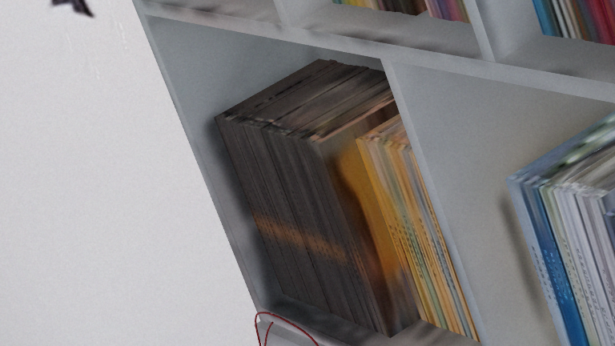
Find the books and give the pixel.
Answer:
(329, 234)

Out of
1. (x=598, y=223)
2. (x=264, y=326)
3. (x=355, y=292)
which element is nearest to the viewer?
(x=598, y=223)

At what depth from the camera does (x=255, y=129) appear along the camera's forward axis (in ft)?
6.853

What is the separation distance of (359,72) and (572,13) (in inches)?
24.67

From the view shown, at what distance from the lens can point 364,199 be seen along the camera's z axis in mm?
2017

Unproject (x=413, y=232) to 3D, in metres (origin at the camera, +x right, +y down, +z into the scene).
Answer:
(0.109, 0.061, 1.990)

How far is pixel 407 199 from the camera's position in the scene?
1.966 meters

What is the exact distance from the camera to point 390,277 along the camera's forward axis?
204.9cm

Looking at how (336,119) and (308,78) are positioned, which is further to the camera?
(308,78)

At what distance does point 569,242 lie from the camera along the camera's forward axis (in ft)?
5.702

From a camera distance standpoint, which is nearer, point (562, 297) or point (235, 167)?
point (562, 297)

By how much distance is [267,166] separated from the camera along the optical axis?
211.3cm

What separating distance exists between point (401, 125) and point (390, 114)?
0.125ft

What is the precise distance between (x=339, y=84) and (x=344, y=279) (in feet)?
0.701

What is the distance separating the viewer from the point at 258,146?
2.105m

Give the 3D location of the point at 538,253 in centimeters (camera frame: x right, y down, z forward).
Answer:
(21.3, 7.4, 179.7)

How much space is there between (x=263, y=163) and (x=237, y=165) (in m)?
0.070

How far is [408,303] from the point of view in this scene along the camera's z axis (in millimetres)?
2067
